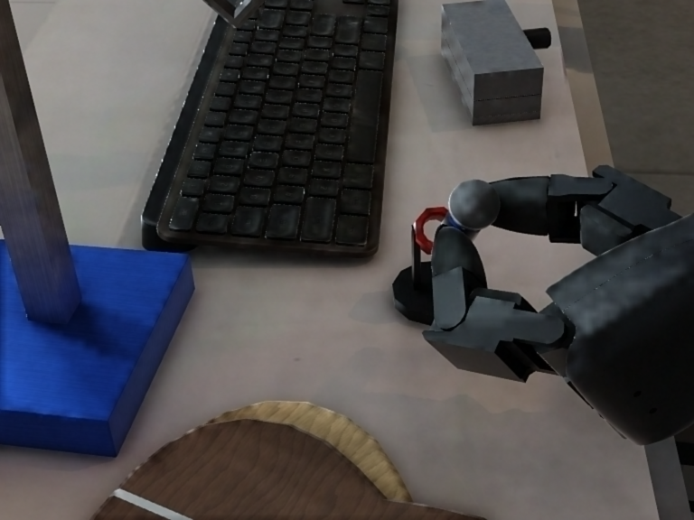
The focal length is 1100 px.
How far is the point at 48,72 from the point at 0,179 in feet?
1.079

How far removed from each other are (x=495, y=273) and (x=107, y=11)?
438 mm

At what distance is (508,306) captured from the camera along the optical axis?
0.407 m

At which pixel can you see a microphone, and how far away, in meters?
[470,205], 0.436 meters

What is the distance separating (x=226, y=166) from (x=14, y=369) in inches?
7.62

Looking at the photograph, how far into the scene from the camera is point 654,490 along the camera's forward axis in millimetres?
477

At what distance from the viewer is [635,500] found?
453mm

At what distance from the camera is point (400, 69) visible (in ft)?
2.497

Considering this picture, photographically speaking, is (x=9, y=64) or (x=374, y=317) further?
(x=374, y=317)

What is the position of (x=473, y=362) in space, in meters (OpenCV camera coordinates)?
(0.049, 0.039, 0.422)

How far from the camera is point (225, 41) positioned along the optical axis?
0.766 metres

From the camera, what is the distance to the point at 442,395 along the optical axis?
1.661 feet

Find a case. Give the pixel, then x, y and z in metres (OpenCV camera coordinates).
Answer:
(486,88), at (0.087, -0.107, 0.680)

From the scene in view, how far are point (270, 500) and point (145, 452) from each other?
6.9 centimetres

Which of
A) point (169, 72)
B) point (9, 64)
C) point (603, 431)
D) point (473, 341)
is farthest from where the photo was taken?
point (169, 72)

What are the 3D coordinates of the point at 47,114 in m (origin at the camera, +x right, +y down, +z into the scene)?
(-0.200, -0.098, 0.733)

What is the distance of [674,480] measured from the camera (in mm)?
481

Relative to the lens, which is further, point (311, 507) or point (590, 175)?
point (590, 175)

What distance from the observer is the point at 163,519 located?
44.6 cm

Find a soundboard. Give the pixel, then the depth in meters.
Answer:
(389, 485), 0.460 meters
